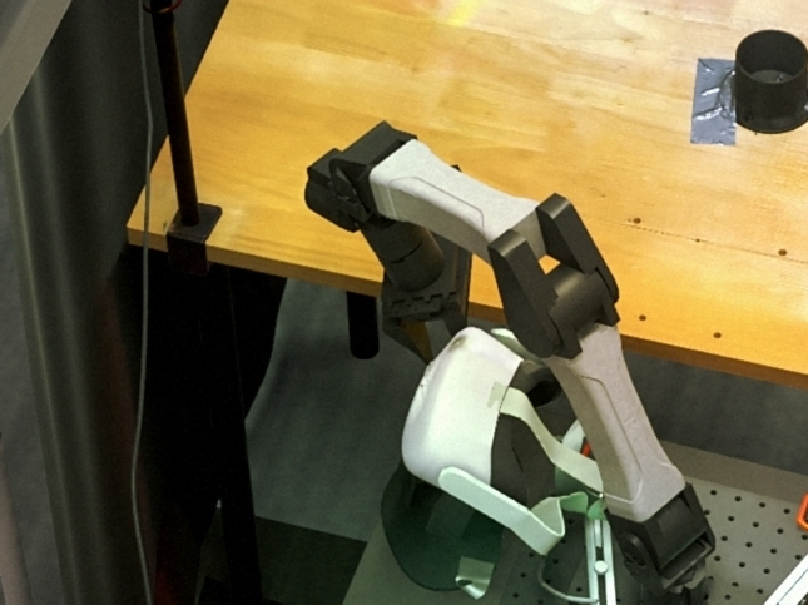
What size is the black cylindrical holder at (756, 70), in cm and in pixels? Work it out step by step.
True size ≈ 11.4 cm
Edge pixels: (769, 29), (774, 133)
Size in pixels = √((774 − 769)² + (133 − 29)²) = 104 px
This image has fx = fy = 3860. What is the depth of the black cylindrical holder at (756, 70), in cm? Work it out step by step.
Distance = focal length × true size / size in pixels = 3860 × 11.4 / 104 = 423.1 cm
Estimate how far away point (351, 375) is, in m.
5.068
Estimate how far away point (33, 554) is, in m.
4.896
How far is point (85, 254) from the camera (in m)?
4.130
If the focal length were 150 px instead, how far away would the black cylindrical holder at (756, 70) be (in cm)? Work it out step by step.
Distance = focal length × true size / size in pixels = 150 × 11.4 / 104 = 16.4 cm
